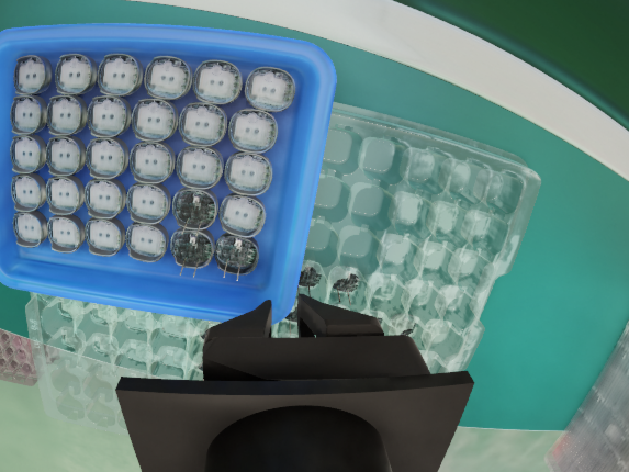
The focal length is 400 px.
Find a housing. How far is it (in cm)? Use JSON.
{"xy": [72, 227], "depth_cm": 24.5}
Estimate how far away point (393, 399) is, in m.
0.103
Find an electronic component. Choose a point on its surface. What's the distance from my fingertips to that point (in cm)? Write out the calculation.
Where the fingertips would meet: pixel (284, 308), depth ≈ 20.7 cm
Electronic component: pixel (235, 250), depth ≈ 25.1 cm
Ahead = object depth - fingertip depth = 25.1 - 20.7 = 4.4 cm
Right of the fingertips ≈ -2.9 cm
Down from the fingertips ≈ -3.1 cm
Total distance = √(ahead² + right² + down²) = √(4.4² + (-2.9)² + (-3.1)²) = 6.1 cm
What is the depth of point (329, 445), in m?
0.090
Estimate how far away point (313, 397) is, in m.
0.102
